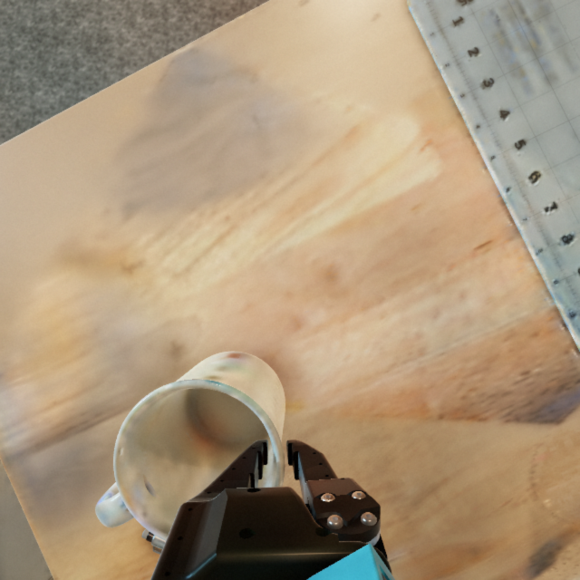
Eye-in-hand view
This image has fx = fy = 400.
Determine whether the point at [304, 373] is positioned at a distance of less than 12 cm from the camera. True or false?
False
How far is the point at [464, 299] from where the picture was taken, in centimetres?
Around 29.2 cm
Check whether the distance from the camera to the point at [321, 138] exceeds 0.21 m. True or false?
True
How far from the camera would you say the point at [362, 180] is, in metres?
Around 0.297 m
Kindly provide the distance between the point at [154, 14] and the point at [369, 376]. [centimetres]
Around 138.1 cm
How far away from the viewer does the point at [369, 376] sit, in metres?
Around 0.297 m
